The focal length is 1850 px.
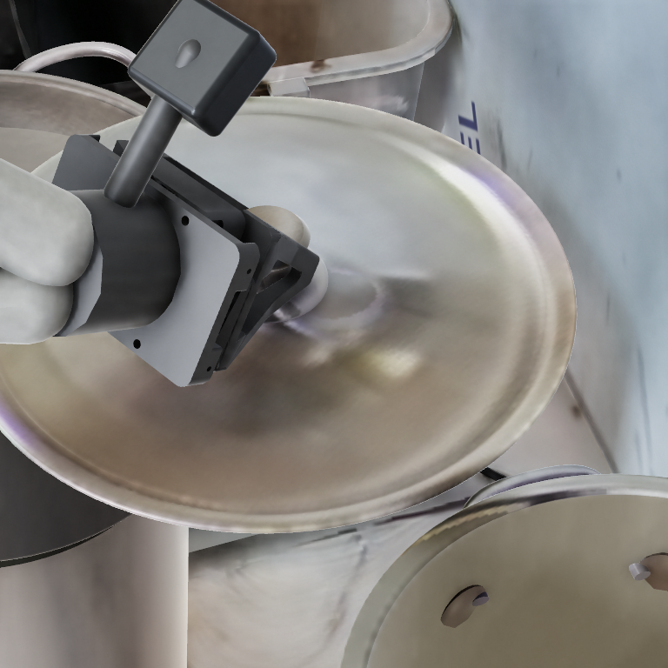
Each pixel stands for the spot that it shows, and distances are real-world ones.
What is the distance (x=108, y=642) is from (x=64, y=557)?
0.328 feet

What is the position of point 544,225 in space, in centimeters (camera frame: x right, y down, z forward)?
(10.0, -5.1, 87.2)

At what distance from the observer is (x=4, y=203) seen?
0.674m

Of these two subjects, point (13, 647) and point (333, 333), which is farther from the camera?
point (13, 647)

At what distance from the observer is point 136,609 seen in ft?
3.514

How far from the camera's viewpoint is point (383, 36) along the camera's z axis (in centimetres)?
177.1

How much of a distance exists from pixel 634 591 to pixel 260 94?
0.639 metres

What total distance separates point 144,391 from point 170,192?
0.319 feet

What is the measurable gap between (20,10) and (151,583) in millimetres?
930

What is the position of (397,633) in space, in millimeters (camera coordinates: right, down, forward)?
(34, 160, 983)

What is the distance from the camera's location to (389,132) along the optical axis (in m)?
0.922

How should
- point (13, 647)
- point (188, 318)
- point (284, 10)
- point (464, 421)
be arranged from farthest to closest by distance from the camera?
point (284, 10), point (13, 647), point (464, 421), point (188, 318)

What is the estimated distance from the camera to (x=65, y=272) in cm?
69.1

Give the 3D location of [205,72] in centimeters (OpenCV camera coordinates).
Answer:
(-4.9, -9.9, 70.1)

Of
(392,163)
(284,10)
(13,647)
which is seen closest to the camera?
(392,163)

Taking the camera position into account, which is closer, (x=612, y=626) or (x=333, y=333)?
(x=333, y=333)

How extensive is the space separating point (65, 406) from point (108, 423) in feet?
0.070

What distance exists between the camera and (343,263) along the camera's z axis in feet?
2.774

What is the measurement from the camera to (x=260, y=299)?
79.4 centimetres

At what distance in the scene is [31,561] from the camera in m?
0.976

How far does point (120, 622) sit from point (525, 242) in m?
0.359

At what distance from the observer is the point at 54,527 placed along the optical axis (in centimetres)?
94.5

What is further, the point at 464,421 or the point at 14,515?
the point at 14,515
